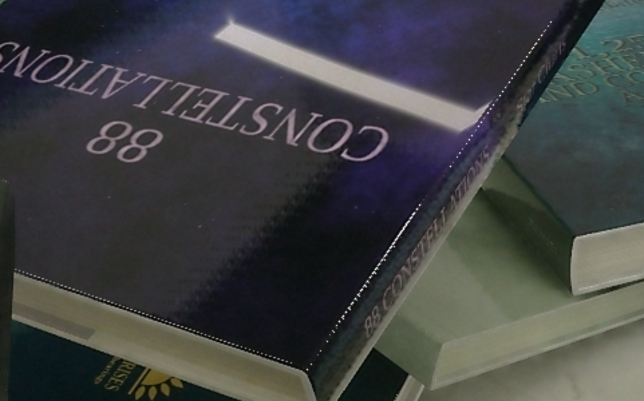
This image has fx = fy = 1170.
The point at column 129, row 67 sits 29.8 cm from the camera.
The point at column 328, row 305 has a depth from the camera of 22.4 cm.
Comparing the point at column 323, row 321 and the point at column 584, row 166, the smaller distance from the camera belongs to the point at column 323, row 321.
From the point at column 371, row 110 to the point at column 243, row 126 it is 3.0 cm.
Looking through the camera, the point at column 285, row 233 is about 24.2 cm away.
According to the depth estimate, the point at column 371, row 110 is 26.9 cm from the camera.
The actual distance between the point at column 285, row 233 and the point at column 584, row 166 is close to 23.9 cm.
